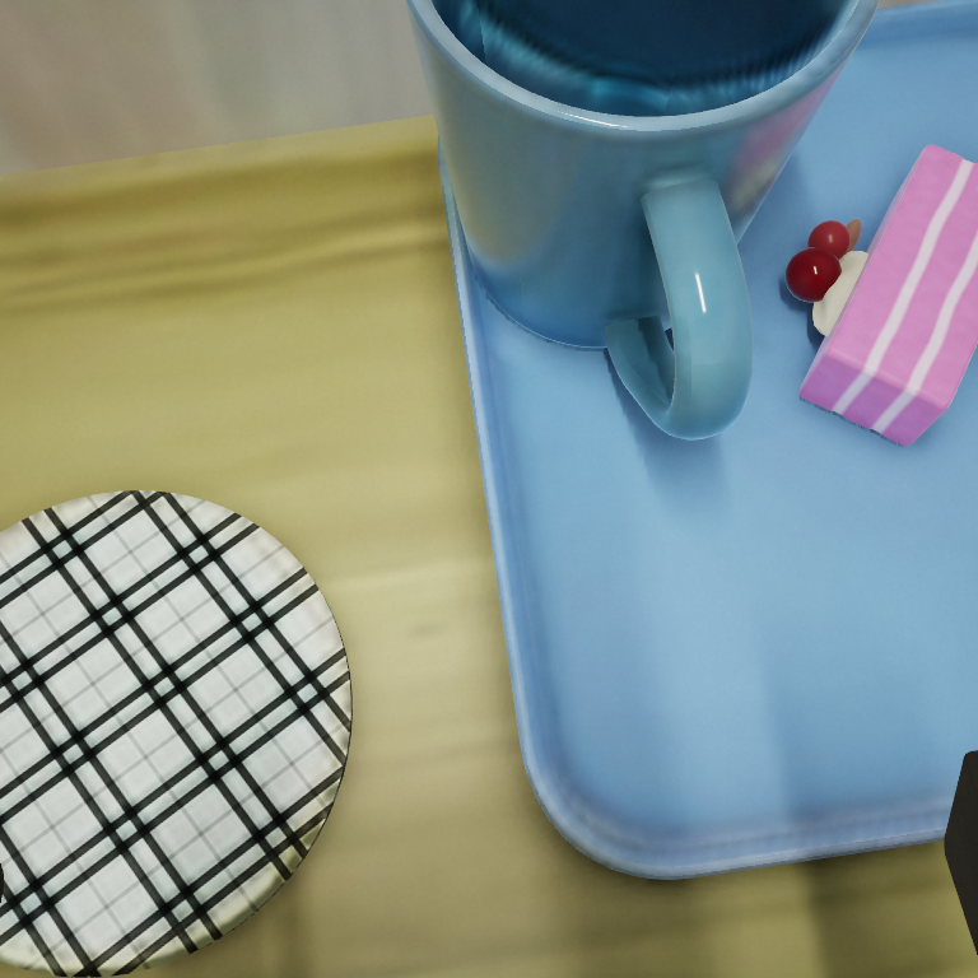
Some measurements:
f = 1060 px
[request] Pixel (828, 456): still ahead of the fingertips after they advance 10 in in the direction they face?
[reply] No.
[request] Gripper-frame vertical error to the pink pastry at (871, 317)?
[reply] Up 0.1 in.
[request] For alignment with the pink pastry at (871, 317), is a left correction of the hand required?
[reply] No.
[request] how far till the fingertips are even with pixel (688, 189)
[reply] Roughly 4.3 in.
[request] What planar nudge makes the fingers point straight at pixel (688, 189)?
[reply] Right 1.6 in, up 1.6 in.
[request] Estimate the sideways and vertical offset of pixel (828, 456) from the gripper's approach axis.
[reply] Right 3.5 in, down 1.3 in.
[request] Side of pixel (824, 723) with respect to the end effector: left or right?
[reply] Right.
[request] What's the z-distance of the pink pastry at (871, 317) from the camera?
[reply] Roughly 9.6 in.
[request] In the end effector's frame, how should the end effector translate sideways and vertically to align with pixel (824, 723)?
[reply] Right 3.2 in, down 3.1 in.
